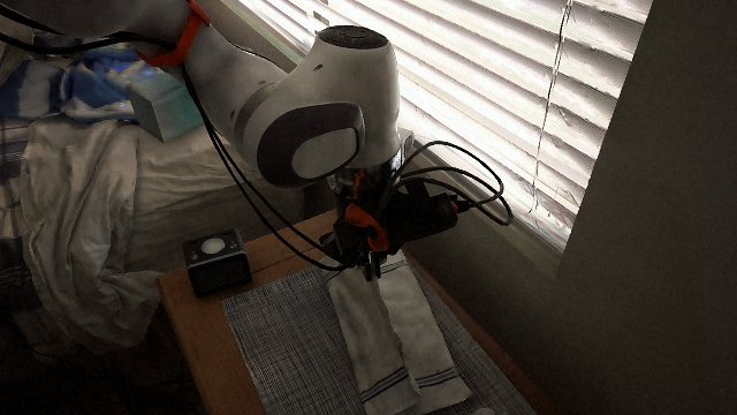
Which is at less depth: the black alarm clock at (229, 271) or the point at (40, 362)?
black alarm clock at (229, 271)

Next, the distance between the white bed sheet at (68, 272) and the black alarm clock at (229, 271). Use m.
0.368

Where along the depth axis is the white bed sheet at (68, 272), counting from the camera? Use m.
0.959

